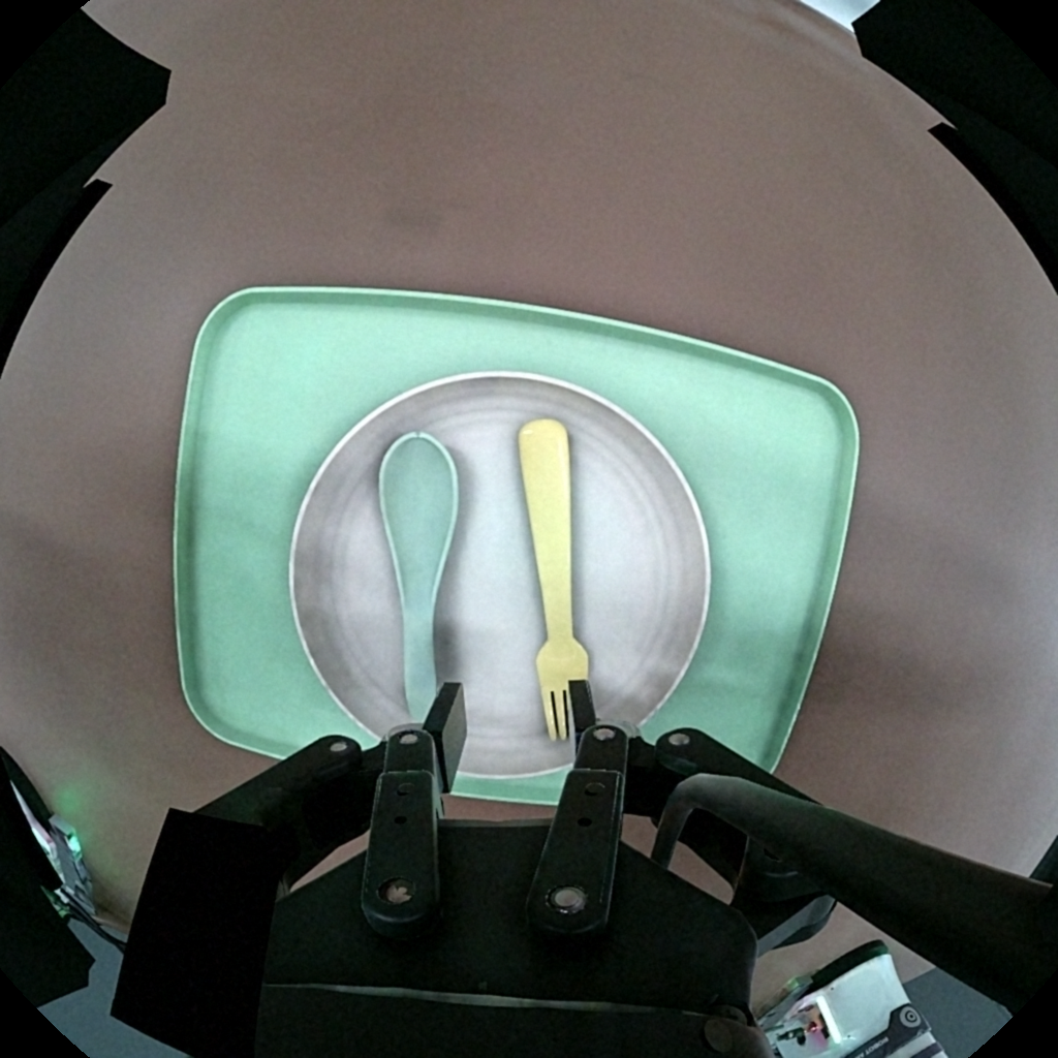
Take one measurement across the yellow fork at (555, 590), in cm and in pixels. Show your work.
Real size ≈ 13.5 cm
Endpoints: (542, 419), (564, 690)
Size in pixels = √((564 − 542)² + (690 − 419)²) = 272 px
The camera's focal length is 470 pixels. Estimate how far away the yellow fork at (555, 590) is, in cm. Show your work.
Depth = focal length × real size / size in pixels = 470 × 13.5 / 272 = 23.3 cm
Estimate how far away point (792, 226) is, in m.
0.220
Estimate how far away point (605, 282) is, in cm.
22.2
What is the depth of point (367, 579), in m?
0.226
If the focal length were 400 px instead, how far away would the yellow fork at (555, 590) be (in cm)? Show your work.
Depth = focal length × real size / size in pixels = 400 × 13.5 / 272 = 19.9 cm
